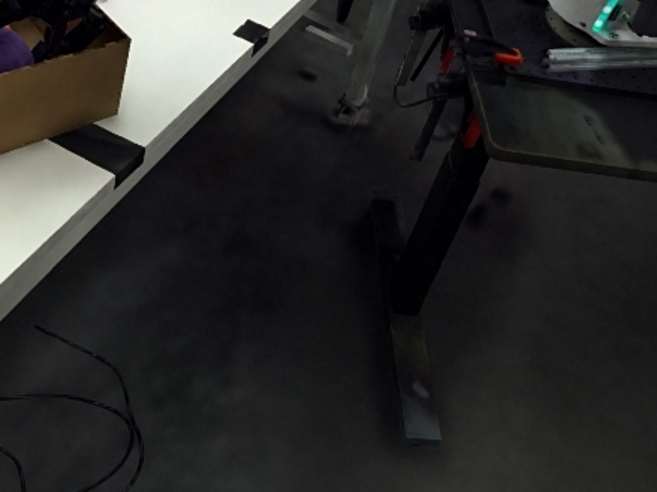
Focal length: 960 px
Seen from the camera, pixel column 638, row 310 lies at a depth of 2.25 meters.
Seen from the camera, pixel column 229, row 455 lies at a depth of 1.74 meters.
Seen from the camera, pixel column 48, row 50 lies at a depth of 1.03 meters.
Seen from the camera, pixel column 121, row 344 lies at a depth of 1.84 meters.
